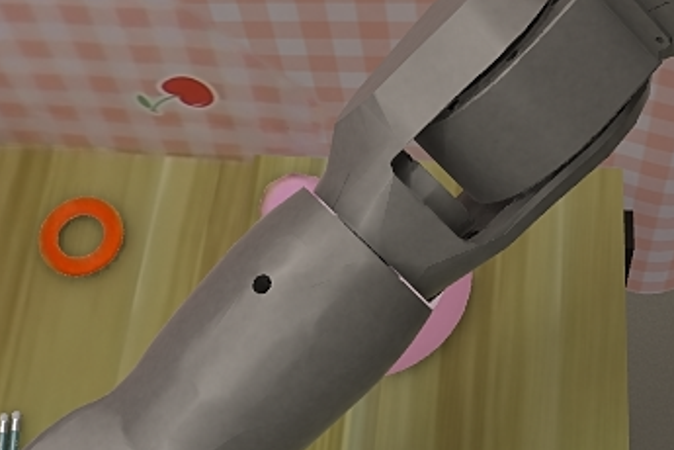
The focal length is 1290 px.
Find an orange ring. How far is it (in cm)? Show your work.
Pixel: (96, 208)
Edges: (39, 236), (122, 236)
Span in pixels = 122 − 39 = 83 px
Real span ≈ 7.5 cm
Depth = focal length × real span / span in pixels = 1290 × 7.5 / 83 = 116.6 cm
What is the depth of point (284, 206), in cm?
66.5
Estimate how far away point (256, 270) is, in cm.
64.6
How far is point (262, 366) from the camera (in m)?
0.639
